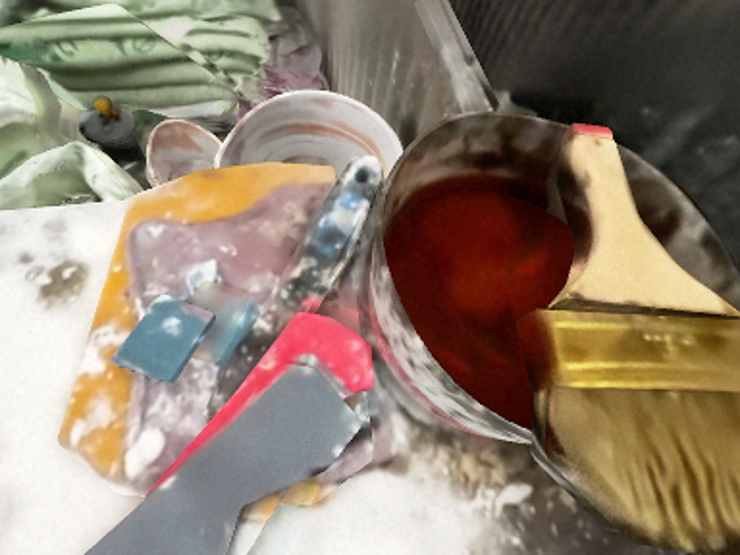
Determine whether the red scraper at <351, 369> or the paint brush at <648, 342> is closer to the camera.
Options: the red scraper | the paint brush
the paint brush
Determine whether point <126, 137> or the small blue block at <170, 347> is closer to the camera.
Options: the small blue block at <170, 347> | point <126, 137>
the small blue block at <170, 347>
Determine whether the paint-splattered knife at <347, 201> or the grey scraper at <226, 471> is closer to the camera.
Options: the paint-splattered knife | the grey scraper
the grey scraper
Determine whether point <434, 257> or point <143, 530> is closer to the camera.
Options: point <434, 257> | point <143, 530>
point <143, 530>
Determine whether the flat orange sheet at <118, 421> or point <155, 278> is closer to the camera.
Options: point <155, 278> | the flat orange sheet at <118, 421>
the flat orange sheet at <118, 421>
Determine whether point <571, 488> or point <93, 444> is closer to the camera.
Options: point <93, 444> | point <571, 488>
point <571, 488>
